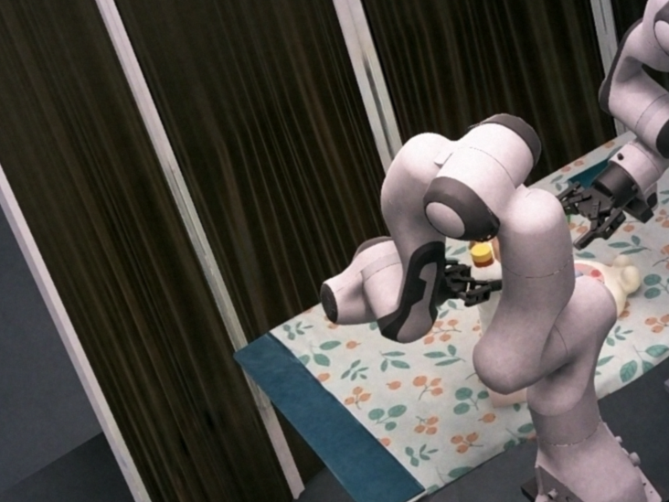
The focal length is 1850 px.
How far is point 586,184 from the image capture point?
3.767 m

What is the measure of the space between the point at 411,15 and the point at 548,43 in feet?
1.057

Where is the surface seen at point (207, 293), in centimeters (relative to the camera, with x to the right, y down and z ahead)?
(-27.0, 9.0, 394.2)

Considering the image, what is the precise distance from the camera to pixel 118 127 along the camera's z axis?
3605 mm

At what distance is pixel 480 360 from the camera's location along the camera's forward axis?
113.07 inches

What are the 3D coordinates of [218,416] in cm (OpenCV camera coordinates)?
(-25.0, 35.8, 398.9)

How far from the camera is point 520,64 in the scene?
4.108m

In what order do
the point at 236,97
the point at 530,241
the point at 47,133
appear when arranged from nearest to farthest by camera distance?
the point at 530,241 < the point at 47,133 < the point at 236,97

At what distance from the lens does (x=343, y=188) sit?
413.5 cm

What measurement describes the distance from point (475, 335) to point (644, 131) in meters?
0.518

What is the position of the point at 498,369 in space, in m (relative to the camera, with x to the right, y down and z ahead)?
(0.253, 0.184, 2.852)

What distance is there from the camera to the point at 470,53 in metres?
4.074

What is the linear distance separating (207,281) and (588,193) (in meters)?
0.944

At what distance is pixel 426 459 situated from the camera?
10.749 feet

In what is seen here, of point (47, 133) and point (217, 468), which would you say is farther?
point (217, 468)

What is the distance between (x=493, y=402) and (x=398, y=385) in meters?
0.209

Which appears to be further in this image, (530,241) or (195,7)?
(195,7)

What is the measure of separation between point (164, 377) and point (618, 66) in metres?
1.151

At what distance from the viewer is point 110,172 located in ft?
11.738

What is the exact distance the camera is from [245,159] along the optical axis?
3918mm

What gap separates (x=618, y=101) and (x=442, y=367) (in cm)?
59.3

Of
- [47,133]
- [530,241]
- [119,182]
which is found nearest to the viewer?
[530,241]
